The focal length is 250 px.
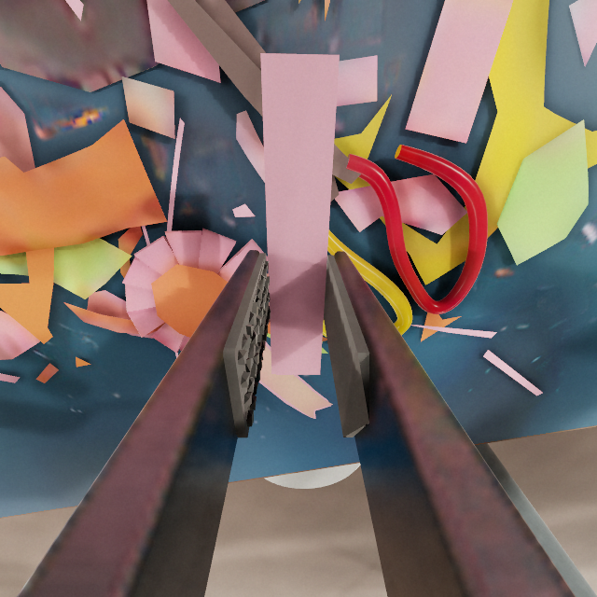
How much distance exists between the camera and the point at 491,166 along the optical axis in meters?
0.120

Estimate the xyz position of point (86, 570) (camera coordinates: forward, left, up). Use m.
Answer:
(0.019, 0.016, -0.021)

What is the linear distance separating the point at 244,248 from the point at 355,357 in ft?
0.329

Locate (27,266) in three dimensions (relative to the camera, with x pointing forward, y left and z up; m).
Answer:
(0.136, 0.147, 0.017)

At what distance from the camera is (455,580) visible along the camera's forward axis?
0.79 inches

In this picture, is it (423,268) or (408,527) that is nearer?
(408,527)

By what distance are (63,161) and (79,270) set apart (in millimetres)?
55

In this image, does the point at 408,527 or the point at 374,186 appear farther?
the point at 374,186

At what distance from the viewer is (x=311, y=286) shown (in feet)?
0.292

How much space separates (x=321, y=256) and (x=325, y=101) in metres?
0.043

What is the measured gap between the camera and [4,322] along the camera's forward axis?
5.99 inches

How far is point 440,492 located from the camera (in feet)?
0.079

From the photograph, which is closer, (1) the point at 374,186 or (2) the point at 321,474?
(1) the point at 374,186

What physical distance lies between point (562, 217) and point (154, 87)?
202mm

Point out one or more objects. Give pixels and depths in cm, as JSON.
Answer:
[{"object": "paper clipping", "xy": [95, 179], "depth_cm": 11.4}, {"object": "pink paper strip", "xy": [297, 78], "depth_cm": 6.6}, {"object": "paper cutout", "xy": [463, 33], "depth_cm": 9.9}, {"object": "green paper scrap", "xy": [547, 175], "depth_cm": 12.1}, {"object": "scissors", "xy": [469, 192], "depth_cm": 11.7}]

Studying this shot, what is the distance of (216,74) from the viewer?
0.103 meters

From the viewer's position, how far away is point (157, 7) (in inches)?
3.71

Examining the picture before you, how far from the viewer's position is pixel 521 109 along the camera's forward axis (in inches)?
4.35
